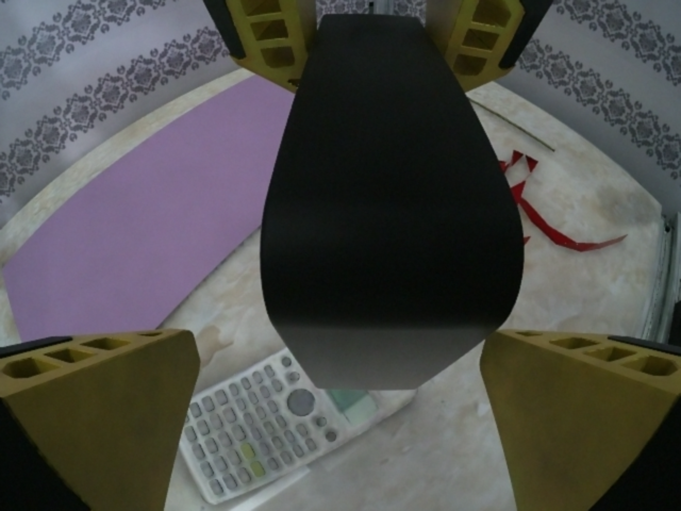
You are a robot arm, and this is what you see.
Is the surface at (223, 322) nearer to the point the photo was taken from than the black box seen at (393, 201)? No
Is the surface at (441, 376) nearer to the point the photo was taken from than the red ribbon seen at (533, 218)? Yes
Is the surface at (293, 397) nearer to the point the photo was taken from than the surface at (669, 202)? Yes
